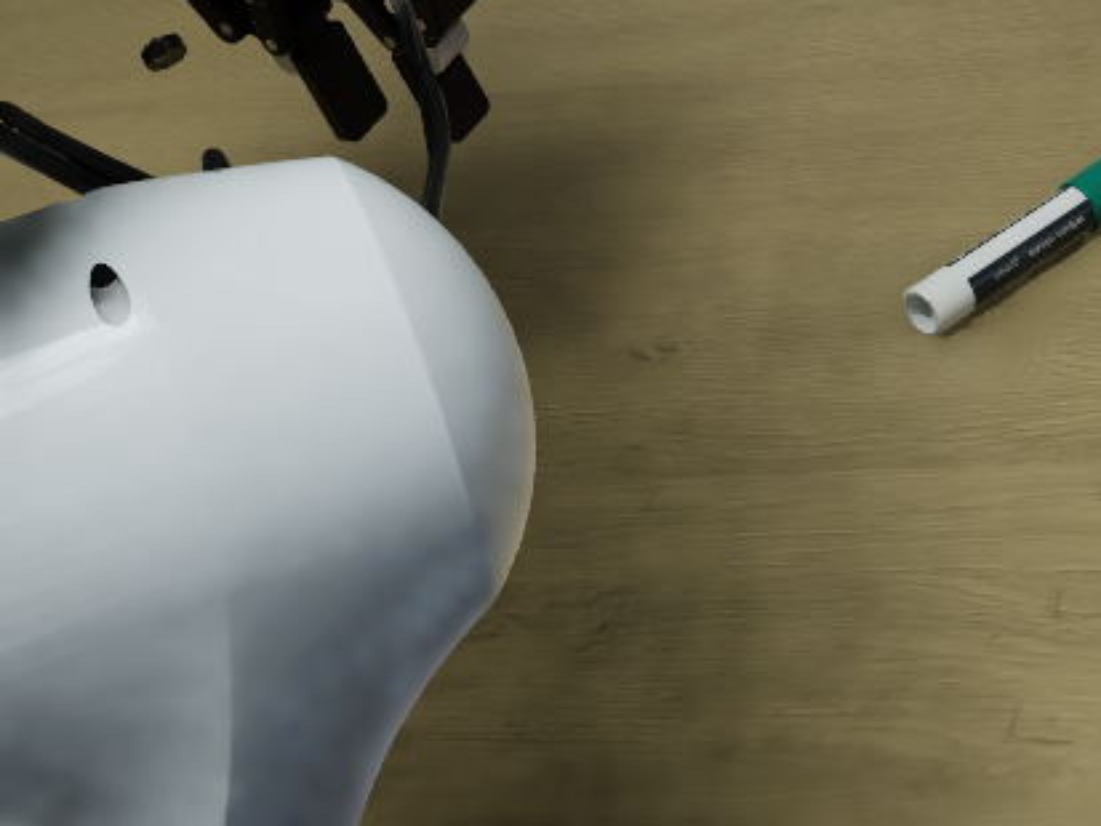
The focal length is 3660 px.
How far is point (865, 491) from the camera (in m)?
1.149
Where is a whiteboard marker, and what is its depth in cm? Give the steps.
Location: (1027, 251)
Opposite edges: (909, 321), (1087, 202)
Size in pixels = √((1087 − 909)² + (321 − 202)²) = 214 px
Physical size ≈ 7.7 cm
Distance = focal length × physical size ÷ size in pixels = 3660 × 7.7 ÷ 214 = 131.7 cm
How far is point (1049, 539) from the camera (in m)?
1.102
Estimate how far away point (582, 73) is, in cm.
147.4
